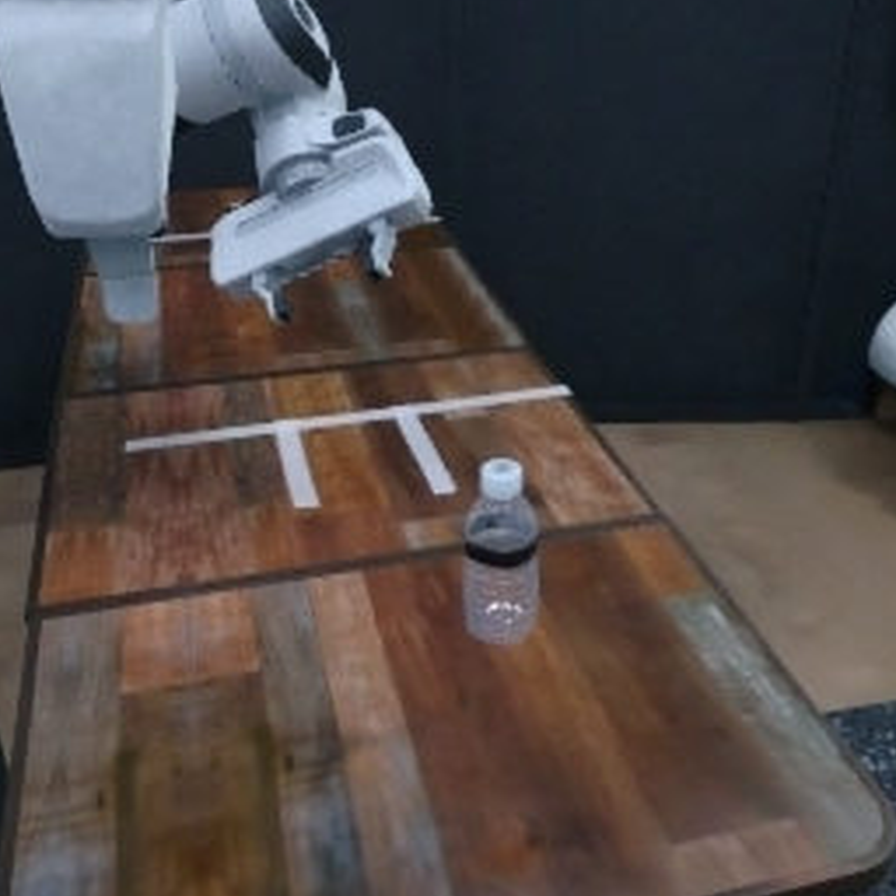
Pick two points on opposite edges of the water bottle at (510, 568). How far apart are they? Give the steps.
True span: about 6.2 cm
Endpoints: (462, 568), (538, 568)
Span in the image = 538 - 462 = 76 px
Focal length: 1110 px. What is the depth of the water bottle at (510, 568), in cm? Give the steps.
Distance from the camera = focal length * true span / span in the image = 1110 * 6.2 / 76 = 90.6 cm
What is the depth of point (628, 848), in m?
0.748
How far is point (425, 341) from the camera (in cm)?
150.0
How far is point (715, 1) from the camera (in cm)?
231.4
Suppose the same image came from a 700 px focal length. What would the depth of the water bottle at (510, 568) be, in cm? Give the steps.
Distance from the camera = focal length * true span / span in the image = 700 * 6.2 / 76 = 57.1 cm
